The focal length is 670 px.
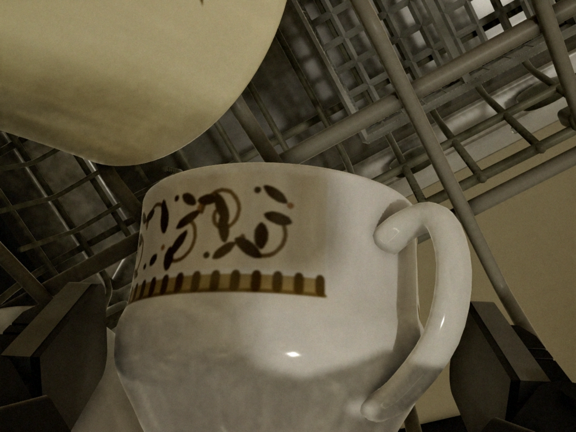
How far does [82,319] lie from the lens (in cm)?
13.2

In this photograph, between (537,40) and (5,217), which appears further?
(5,217)

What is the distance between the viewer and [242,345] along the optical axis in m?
0.12

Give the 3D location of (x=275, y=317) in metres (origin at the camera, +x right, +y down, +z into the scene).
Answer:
(-0.002, 0.018, 0.117)

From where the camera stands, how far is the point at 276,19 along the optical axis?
0.13 metres

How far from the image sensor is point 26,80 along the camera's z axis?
109 mm

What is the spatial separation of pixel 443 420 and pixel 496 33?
45.3 centimetres

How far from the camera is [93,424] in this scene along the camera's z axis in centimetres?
14.7

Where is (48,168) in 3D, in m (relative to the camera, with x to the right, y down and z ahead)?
(-0.192, -0.038, 0.538)

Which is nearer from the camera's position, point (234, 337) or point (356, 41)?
point (234, 337)

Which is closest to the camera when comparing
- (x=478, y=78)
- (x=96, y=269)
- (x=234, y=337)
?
(x=234, y=337)

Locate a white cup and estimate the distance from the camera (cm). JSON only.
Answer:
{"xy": [281, 270], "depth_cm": 12.2}

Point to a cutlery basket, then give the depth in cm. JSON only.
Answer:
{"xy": [435, 11], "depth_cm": 35.5}

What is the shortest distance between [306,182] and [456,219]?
2.9 centimetres

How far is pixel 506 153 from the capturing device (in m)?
0.68

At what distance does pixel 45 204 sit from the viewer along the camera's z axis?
535 mm

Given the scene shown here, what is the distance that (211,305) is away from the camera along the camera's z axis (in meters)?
0.12

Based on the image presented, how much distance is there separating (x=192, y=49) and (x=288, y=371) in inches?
2.35

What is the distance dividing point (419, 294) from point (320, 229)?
62.2 centimetres

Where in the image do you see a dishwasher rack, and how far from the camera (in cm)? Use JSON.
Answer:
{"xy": [557, 15], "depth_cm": 15.6}
